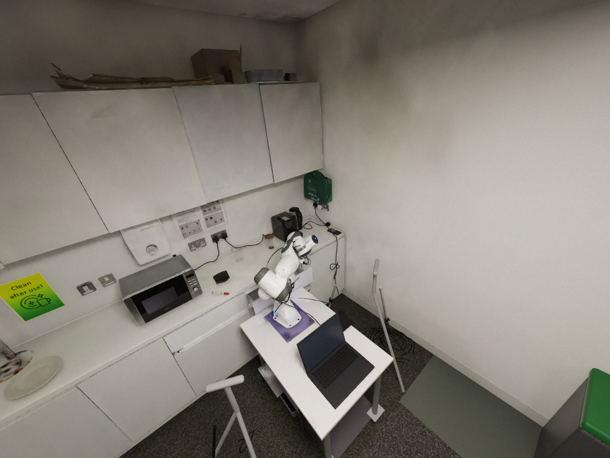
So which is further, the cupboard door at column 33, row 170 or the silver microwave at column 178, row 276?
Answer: The silver microwave.
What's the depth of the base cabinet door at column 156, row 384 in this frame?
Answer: 1.6m.
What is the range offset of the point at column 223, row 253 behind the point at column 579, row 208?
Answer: 1.1m.
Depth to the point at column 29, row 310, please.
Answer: 1.5m.
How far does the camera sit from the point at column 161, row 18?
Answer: 1.5m.
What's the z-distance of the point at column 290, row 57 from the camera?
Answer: 2.1m.
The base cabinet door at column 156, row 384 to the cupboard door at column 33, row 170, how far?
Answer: 1.5m.
